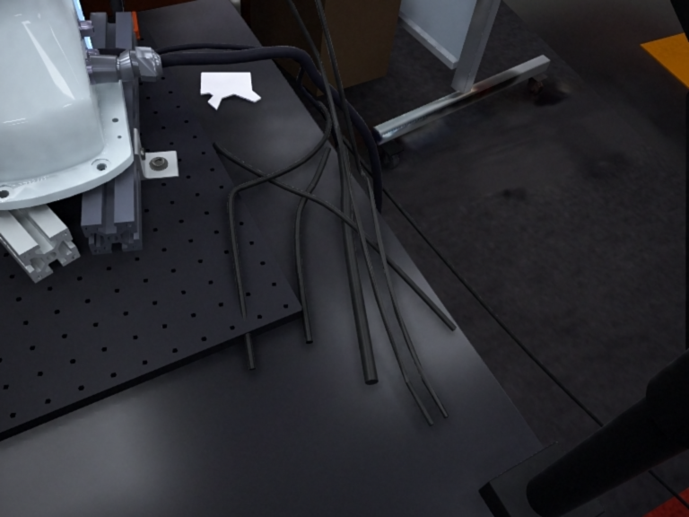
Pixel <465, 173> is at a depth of 173 centimeters.
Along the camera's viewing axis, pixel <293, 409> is 51 centimeters out.
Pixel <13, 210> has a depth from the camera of 54 centimeters.
